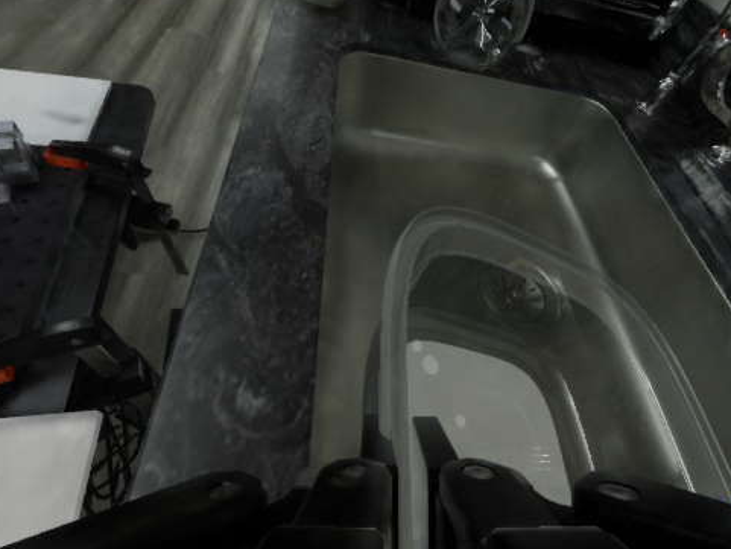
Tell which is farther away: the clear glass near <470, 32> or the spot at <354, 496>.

The clear glass near <470, 32>

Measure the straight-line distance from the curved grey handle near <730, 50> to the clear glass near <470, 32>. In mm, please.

293 mm

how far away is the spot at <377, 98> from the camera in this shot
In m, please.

0.542 m

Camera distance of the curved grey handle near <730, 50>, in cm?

40.3 cm

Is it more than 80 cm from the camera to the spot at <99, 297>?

No

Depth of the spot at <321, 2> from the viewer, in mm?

505 mm

